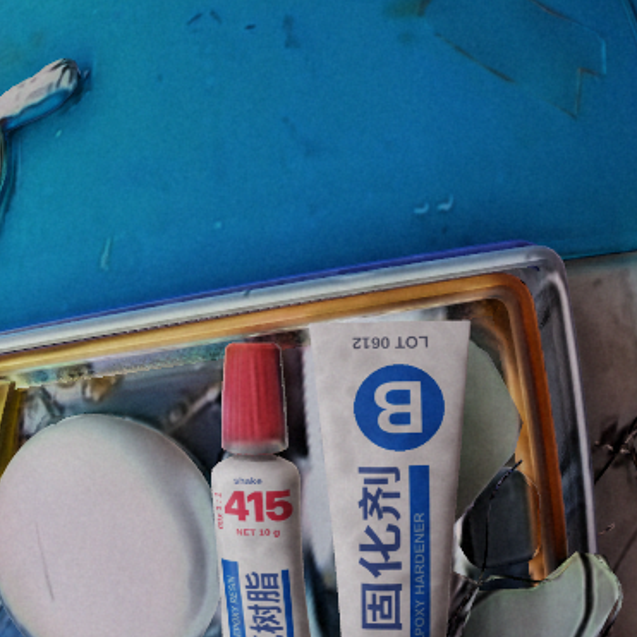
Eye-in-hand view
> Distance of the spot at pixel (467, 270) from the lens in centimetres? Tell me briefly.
Around 8.0 centimeters.
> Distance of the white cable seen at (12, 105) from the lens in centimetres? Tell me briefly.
Around 9.9 centimeters.
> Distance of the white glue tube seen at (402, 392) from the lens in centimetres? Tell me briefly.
Around 7.1 centimeters.
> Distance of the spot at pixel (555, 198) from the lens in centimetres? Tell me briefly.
Around 9.3 centimeters.
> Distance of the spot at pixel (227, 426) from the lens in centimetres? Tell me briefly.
Around 8.2 centimeters.
